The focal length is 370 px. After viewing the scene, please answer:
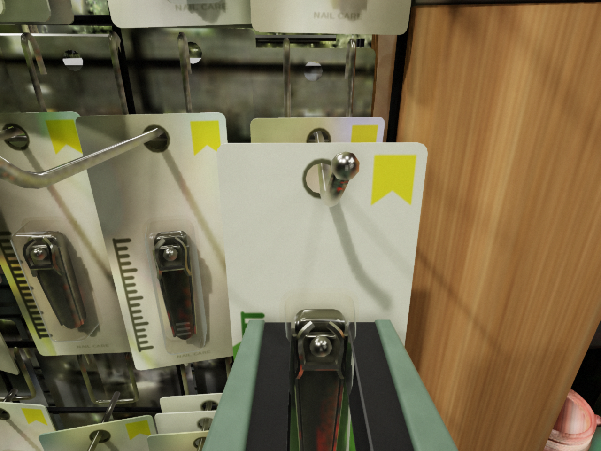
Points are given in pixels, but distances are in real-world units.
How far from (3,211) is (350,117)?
149 mm

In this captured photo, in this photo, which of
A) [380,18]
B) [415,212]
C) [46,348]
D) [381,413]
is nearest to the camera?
[381,413]

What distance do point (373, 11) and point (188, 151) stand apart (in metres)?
0.082

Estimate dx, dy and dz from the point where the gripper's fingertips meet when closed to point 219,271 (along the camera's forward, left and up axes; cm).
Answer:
(6.1, 4.2, 1.7)

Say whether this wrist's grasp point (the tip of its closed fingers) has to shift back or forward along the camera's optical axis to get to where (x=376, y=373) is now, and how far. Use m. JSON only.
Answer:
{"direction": "back", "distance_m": 0.020}

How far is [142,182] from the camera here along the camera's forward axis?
144 mm

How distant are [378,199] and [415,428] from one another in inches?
2.05

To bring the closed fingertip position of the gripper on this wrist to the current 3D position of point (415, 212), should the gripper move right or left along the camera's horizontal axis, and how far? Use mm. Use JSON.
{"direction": "right", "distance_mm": 25}

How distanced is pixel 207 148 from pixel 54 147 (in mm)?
60

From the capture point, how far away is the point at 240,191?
9.5 centimetres

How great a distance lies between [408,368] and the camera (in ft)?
0.286

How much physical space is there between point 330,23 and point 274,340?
100 mm

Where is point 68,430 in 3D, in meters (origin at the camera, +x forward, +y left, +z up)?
(0.181, 0.114, -0.101)

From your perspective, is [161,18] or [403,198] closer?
[403,198]

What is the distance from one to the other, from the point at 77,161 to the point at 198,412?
0.155 metres

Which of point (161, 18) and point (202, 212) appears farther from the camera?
point (202, 212)

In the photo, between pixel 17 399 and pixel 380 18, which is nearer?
pixel 380 18

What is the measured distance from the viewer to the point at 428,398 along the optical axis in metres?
0.079

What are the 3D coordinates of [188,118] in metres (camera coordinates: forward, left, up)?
(0.138, 0.042, 0.040)

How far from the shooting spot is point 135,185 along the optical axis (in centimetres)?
14.4

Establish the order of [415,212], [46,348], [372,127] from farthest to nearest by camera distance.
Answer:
[46,348], [372,127], [415,212]

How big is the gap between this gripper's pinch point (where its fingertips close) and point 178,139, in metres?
0.094

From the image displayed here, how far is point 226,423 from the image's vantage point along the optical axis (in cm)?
7.3

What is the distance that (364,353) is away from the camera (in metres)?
0.093

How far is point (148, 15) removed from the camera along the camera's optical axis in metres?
0.115

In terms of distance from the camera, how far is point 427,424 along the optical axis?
73 millimetres

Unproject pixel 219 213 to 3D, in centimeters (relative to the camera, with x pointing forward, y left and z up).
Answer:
(15.7, 3.4, 0.5)
